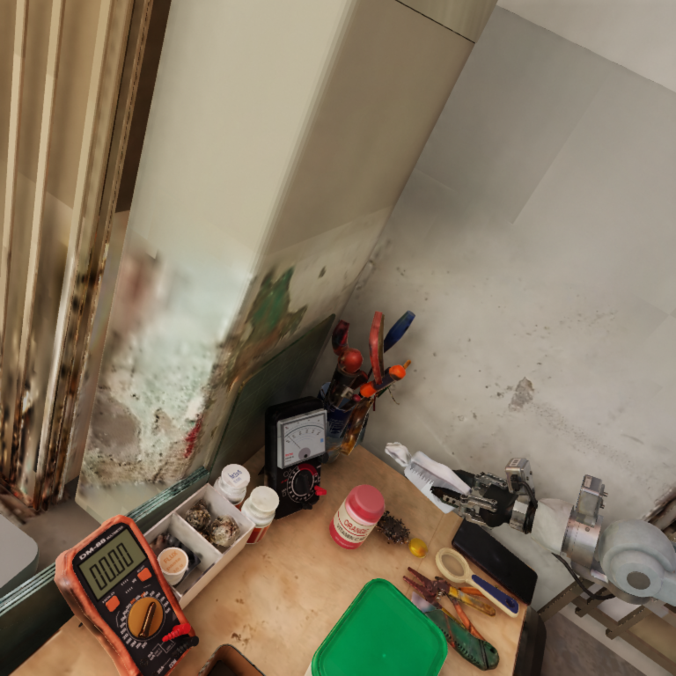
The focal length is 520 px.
In the real scene, the orange screwdriver seen at (369, 390) and the black analog multimeter seen at (290, 439) are separated by 15.4 cm, point to point.
As far as I can tell, the surface at (515, 506) is 77.6 cm from the camera.
The camera is separated from the black analog multimeter seen at (290, 439) by 80.8 cm.
The surface at (619, 567) lies at roughly 68.8 cm from the camera.
Comparing the wire stripper seen at (428, 584) with the surface at (134, 308), the object at greater depth is the wire stripper seen at (428, 584).
In this photo, of the surface at (216, 111) and the surface at (532, 378), the more distant one is the surface at (532, 378).
